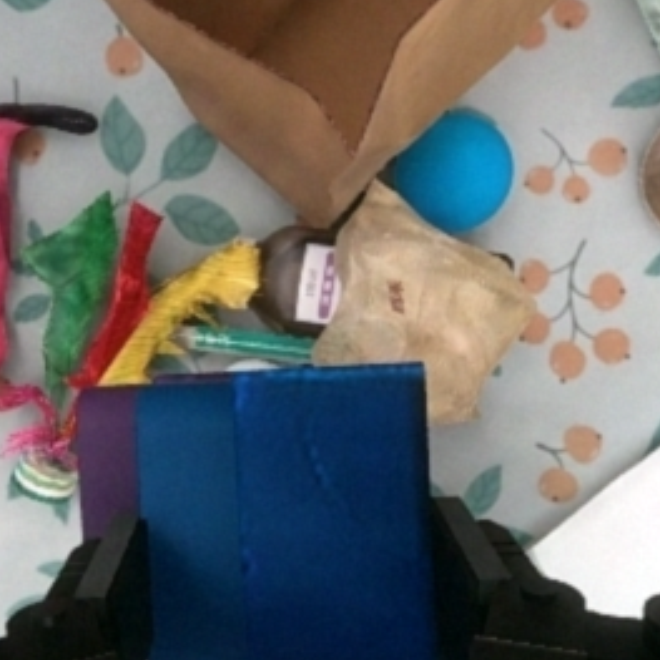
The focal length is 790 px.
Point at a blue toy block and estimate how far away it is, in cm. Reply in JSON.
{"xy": [252, 473], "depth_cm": 14.4}
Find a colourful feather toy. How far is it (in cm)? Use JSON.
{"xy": [46, 473], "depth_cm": 46.0}
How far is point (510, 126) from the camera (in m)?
0.447
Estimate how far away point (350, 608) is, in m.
0.145
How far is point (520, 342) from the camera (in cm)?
46.5
